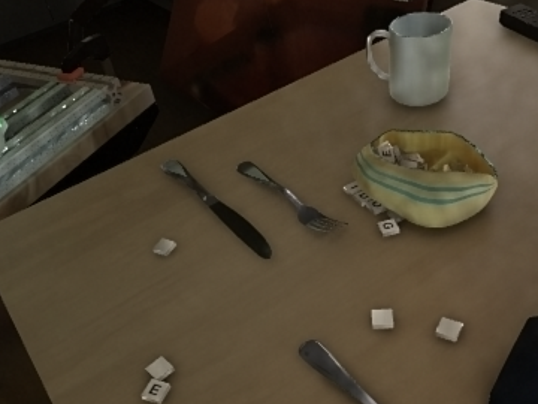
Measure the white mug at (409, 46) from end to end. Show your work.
Physical span ≈ 12.3 cm
Edges: (409, 13), (409, 105)
Span in pixels = 105 − 13 = 92 px
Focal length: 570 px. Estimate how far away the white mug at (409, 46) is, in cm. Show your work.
Depth = focal length × physical span / span in pixels = 570 × 12.3 / 92 = 76.2 cm
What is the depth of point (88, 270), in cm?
63.8
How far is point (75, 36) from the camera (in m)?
1.158
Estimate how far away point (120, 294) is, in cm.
60.4
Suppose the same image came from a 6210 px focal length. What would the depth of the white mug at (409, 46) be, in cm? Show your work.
Depth = focal length × physical span / span in pixels = 6210 × 12.3 / 92 = 830.2 cm
